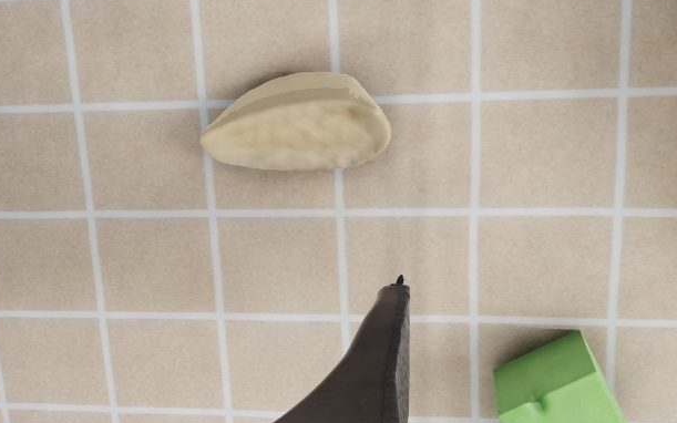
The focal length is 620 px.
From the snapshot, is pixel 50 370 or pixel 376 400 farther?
pixel 50 370

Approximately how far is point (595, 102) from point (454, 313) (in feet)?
0.284

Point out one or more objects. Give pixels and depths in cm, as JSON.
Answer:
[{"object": "beige dumpling", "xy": [296, 122], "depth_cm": 19.4}]

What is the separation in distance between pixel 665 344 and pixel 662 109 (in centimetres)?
8.1

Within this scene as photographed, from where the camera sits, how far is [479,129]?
0.675 feet

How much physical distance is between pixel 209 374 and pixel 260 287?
1.66 inches

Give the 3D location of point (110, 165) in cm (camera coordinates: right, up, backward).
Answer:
(-8.2, 1.7, -23.6)

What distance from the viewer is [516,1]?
19.6 centimetres

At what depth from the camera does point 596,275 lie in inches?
8.14

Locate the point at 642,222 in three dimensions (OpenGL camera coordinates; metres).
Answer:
(0.101, -0.004, -0.199)

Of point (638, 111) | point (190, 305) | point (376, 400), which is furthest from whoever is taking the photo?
point (190, 305)

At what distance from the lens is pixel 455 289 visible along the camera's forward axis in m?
0.218

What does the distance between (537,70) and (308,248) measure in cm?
10.0

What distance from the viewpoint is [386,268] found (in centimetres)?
22.1

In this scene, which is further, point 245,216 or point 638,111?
point 245,216

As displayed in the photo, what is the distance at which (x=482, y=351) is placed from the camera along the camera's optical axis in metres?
0.221

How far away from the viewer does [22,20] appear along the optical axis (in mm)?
231

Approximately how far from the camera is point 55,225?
0.804ft
